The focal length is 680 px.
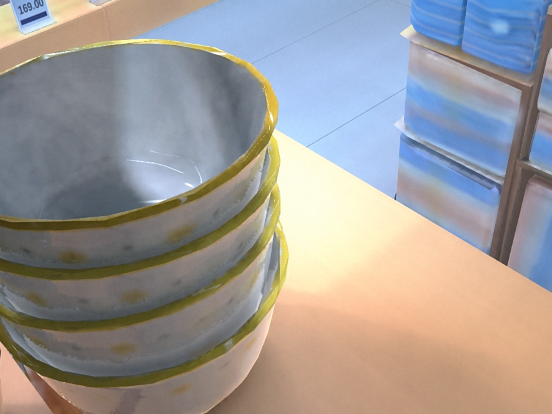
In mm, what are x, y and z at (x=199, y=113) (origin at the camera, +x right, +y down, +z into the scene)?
(-32, -38, 279)

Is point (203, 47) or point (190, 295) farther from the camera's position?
point (203, 47)

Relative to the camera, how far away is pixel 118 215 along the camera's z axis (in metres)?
0.187

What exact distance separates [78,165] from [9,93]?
0.139 ft

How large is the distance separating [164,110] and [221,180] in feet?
0.320

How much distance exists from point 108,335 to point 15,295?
34 millimetres

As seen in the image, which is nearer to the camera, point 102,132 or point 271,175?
point 271,175

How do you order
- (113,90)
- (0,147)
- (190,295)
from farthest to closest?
(113,90), (0,147), (190,295)

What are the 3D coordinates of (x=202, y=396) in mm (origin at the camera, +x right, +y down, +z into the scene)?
(-28, 71, 255)

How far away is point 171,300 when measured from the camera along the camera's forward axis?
0.717ft

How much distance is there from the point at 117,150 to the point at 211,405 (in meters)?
0.114

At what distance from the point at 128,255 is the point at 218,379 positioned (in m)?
0.075

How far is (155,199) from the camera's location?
0.284 metres

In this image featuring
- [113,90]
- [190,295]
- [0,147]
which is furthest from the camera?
[113,90]

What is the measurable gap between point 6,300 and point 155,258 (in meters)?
0.085

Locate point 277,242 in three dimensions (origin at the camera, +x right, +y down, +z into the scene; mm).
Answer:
(0, 14, 275)

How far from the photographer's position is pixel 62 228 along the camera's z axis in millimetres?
185

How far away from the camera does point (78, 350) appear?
0.735ft

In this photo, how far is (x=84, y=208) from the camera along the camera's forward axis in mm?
280

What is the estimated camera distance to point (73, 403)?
0.846 ft

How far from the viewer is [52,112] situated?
0.275m

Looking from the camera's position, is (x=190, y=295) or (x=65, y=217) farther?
(x=65, y=217)

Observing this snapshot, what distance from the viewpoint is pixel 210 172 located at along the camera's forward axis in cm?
28.2
